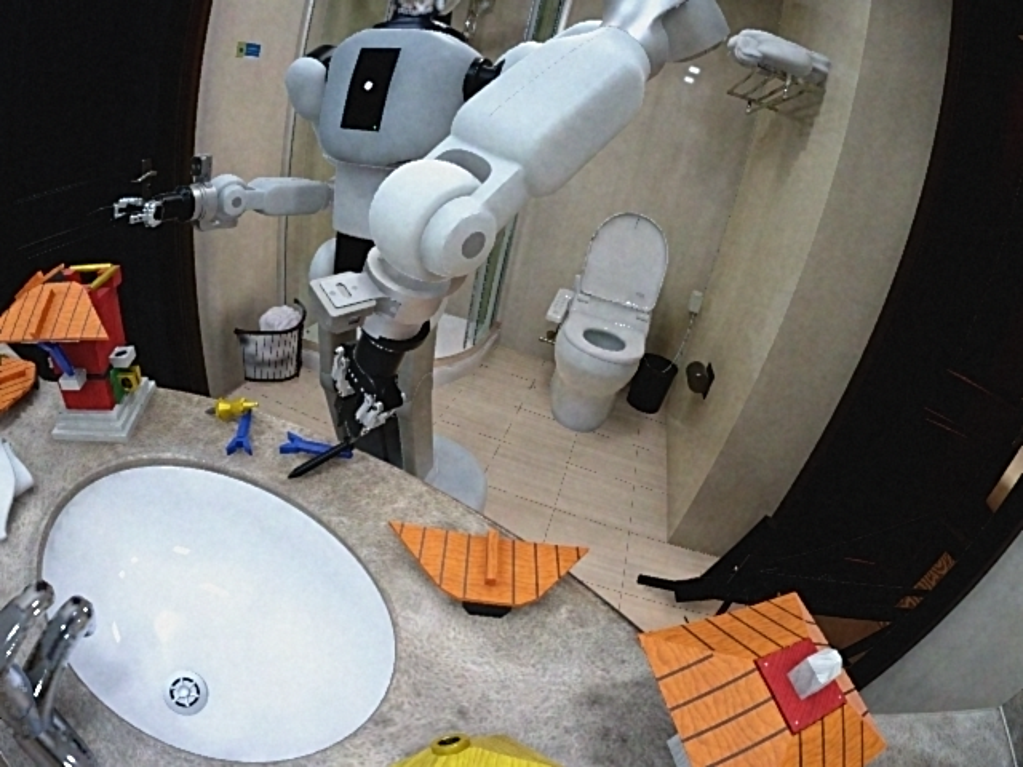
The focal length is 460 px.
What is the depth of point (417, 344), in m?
0.408
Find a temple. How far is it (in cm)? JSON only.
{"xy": [106, 360], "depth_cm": 44.9}
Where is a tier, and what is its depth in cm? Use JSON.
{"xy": [776, 692], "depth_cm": 21.1}
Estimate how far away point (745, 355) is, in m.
1.416
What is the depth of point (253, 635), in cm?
45.6
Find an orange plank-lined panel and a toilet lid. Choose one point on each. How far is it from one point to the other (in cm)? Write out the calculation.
Orange plank-lined panel: pixel (470, 577), depth ≈ 42.5 cm
Toilet lid: pixel (616, 267), depth ≈ 212.6 cm
Offset across the image ≈ 92.5 cm
Depth offset = 212.6 − 42.5 = 170.1 cm
Total distance = √(offset across the image² + depth offset²) = √(92.5² + 170.1²) = 193.6 cm
